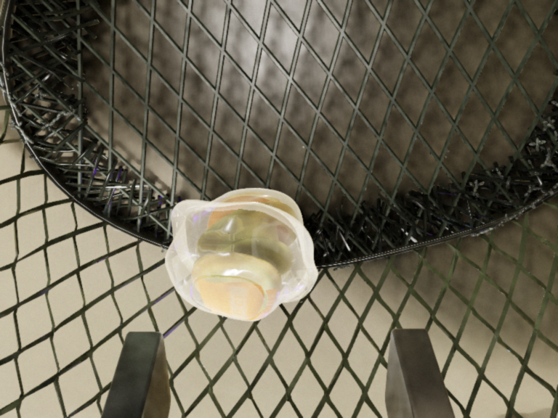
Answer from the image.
> How much do I need to move up or down, in my own frame, to center the gripper on the black wire mesh basket at (x=548, y=192)? Roughly is fine. Reply in plain English.
Shift 2 cm up to line up.
> What is the current distance between the fingertips and the clear plastic food package? Roughly is fine. Reply in plain English.
3 cm.
> Quick one: gripper-relative move to point (x=229, y=71), all three components? Roughly is fine. Reply in plain English.
Point (x=229, y=71) is 1 cm left, 5 cm up and 5 cm forward.
